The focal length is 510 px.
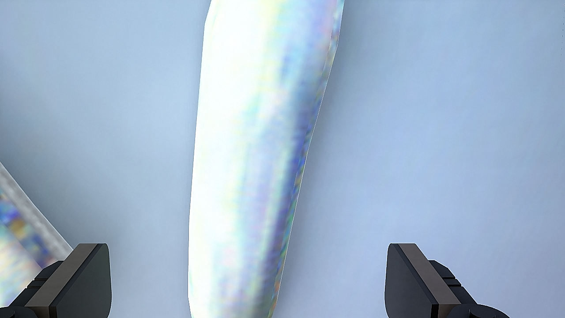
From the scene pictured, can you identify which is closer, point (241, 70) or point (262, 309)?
point (241, 70)

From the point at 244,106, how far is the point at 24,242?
0.104 metres

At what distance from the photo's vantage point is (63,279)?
11.8 centimetres

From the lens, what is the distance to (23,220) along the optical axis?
203mm

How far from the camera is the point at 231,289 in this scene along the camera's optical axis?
0.203 meters

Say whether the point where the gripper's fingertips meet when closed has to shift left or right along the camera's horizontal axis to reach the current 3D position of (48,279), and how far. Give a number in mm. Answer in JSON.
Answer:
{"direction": "left", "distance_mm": 45}

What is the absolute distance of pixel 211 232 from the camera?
0.198 m

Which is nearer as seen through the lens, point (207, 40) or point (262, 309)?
point (207, 40)

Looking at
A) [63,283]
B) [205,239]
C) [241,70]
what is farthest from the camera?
[205,239]

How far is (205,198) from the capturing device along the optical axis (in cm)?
19.7

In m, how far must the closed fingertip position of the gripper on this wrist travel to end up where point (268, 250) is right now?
0.052

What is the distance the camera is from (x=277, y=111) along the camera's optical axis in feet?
0.595

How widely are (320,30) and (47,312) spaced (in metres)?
0.122

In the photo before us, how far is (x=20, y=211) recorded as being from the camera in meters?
0.204

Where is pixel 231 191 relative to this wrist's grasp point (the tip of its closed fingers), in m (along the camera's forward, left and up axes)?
(0.040, 0.010, 0.020)

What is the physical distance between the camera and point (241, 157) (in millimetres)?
187

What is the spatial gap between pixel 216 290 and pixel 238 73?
88 millimetres

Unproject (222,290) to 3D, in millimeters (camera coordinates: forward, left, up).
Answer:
(204, 24, -53)

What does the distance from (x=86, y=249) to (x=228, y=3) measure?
0.094 meters

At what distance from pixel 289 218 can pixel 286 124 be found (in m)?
0.043

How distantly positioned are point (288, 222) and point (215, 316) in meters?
0.049

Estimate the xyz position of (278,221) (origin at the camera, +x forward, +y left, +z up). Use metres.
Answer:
(0.200, 0.002, -0.025)

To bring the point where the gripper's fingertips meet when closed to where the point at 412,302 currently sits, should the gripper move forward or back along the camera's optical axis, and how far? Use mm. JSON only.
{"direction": "back", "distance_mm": 26}

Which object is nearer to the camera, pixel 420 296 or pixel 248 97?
pixel 420 296

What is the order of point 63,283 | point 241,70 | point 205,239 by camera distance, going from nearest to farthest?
point 63,283 → point 241,70 → point 205,239

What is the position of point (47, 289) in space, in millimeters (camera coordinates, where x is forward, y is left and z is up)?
(113, 53, -29)

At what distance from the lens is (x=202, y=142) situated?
0.637ft
